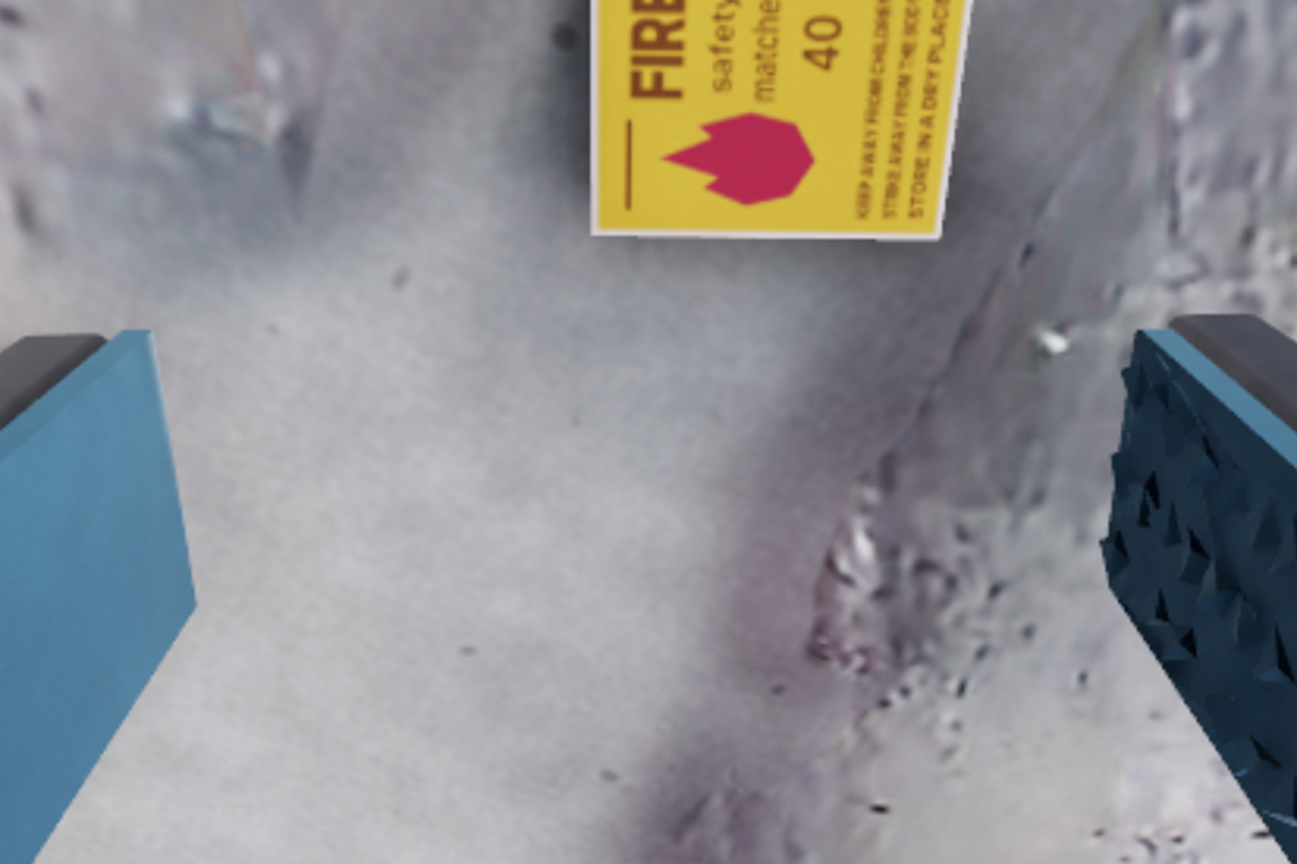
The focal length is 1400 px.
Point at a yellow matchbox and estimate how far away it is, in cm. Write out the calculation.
Position in the image: (755, 39)
Edges: (590, 89), (960, 89)
Size in pixels = 960 - 590 = 370 px
True size ≈ 4.8 cm
Distance = focal length × true size / size in pixels = 1400 × 4.8 / 370 = 18.2 cm
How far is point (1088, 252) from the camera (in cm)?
21.3
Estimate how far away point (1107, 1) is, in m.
0.193
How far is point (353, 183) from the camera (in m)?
0.206
